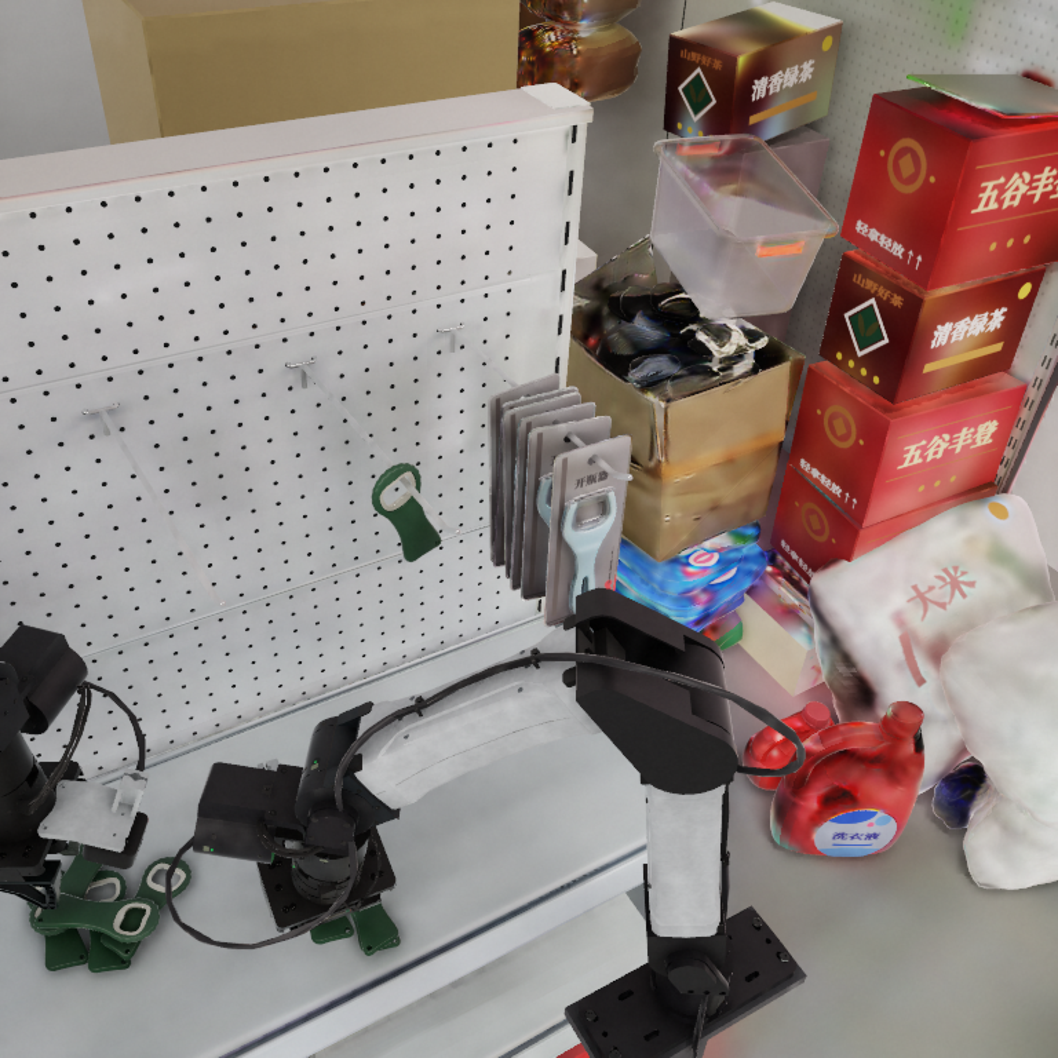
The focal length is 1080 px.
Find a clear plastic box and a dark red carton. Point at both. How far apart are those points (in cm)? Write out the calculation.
Clear plastic box: pixel (743, 248), depth ≈ 197.7 cm
Dark red carton: pixel (722, 80), depth ≈ 219.3 cm
Difference across the image ≈ 39.8 cm
Depth difference = 219.3 - 197.7 = 21.6 cm
Distance = √(difference across the image² + depth difference²) = √(39.8² + 21.6²) = 45.3 cm
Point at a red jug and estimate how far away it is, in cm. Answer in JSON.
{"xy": [869, 792], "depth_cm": 200.3}
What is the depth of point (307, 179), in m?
0.871
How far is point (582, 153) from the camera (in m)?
0.998
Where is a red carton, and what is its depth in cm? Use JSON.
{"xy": [825, 536], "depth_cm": 234.8}
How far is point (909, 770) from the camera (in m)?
1.980
